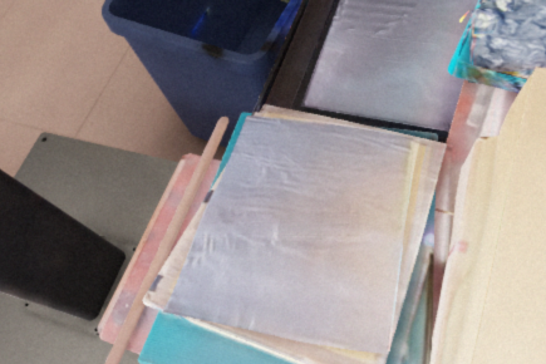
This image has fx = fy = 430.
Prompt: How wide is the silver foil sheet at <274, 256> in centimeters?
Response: 19.8

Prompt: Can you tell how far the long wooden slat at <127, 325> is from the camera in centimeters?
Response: 45.0

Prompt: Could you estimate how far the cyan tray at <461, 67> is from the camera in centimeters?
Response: 48.2

